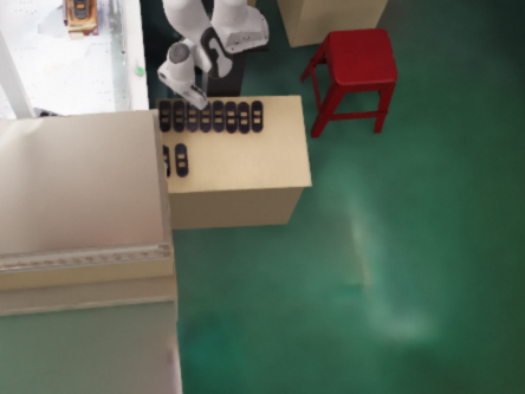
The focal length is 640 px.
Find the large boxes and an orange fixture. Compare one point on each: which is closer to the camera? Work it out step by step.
Large boxes: pixel (154, 288), depth ~ 193.9 cm
Orange fixture: pixel (82, 30), depth ~ 217.1 cm
Depths: 193.9 < 217.1
Answer: large boxes
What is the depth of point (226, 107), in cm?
250.6
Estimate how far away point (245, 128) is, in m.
2.478
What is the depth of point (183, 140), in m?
2.454
